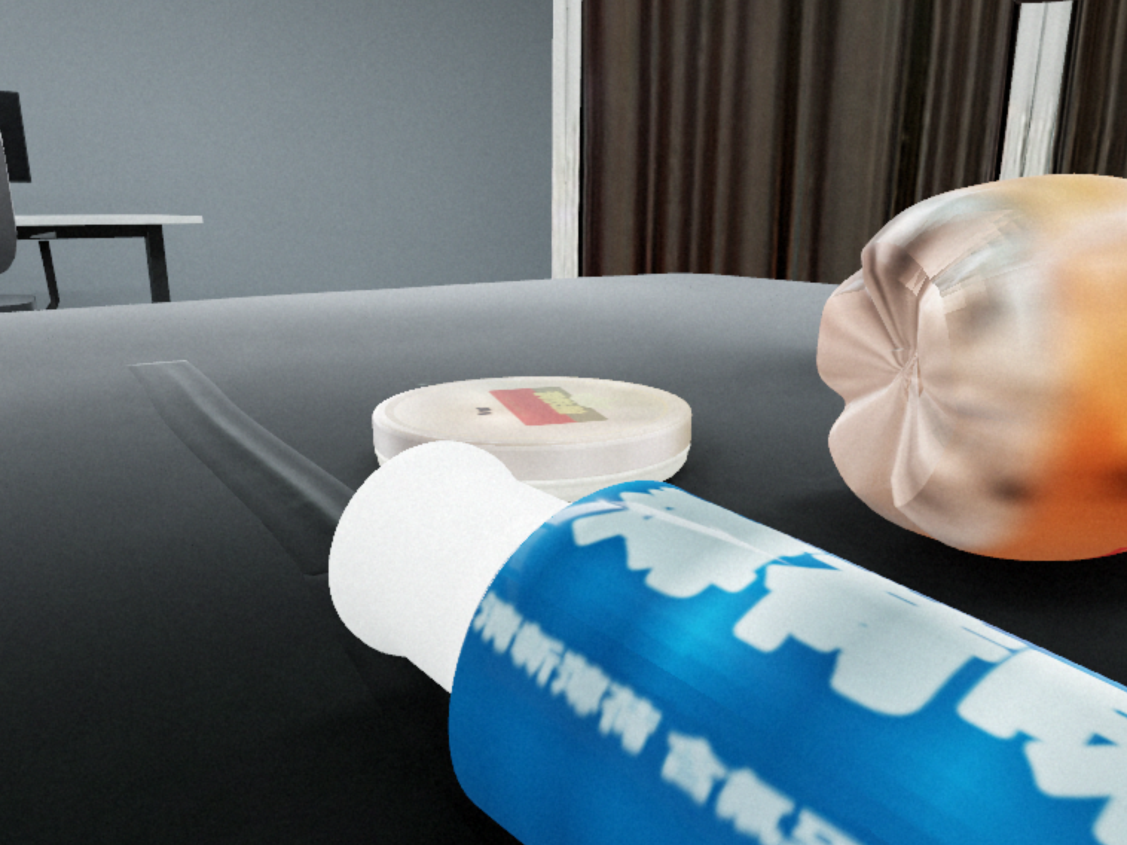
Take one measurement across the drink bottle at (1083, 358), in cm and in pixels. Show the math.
Real span ~ 6.1 cm
Edge pixels: (1083, 174), (1083, 558)
Span in the image = 558 - 174 = 384 px
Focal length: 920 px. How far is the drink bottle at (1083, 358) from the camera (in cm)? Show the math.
Depth = focal length * real span / span in the image = 920 * 6.1 / 384 = 14.6 cm
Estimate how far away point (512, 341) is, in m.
0.428
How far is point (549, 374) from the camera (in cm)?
34.6
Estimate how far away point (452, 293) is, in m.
0.652
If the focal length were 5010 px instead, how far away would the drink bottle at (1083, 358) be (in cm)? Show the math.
Depth = focal length * real span / span in the image = 5010 * 6.1 / 384 = 79.6 cm
